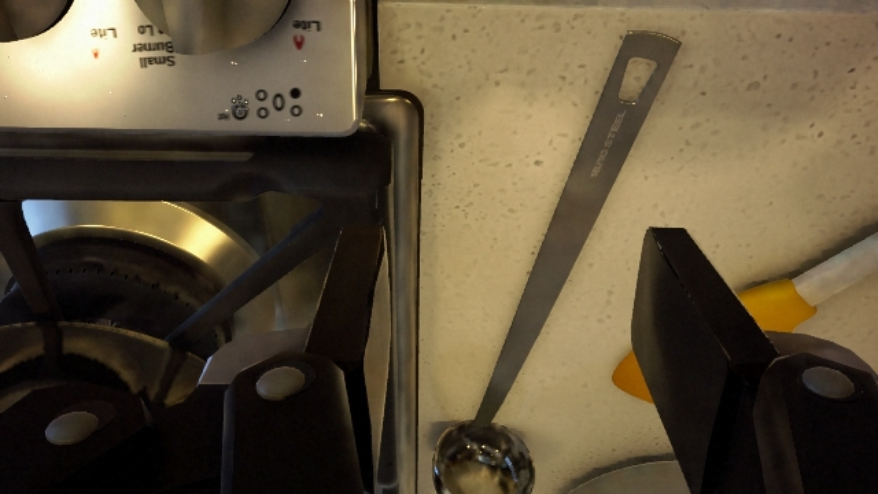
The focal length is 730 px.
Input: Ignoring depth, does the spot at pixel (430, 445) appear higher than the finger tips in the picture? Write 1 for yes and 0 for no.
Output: 0
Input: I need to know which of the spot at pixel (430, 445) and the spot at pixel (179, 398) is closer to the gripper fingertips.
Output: spot at pixel (179, 398)
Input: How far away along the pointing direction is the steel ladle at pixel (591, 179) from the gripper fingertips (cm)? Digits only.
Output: 18.8
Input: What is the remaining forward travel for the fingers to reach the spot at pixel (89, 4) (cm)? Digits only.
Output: 14.7
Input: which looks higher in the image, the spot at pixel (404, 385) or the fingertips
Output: the fingertips
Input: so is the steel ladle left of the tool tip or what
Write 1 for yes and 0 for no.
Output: 0
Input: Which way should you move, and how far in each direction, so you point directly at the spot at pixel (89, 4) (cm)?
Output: 12.7 to the left / 2.2 up
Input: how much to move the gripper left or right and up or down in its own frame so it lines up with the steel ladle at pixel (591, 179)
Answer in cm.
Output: 5.3 to the right / 5.5 down
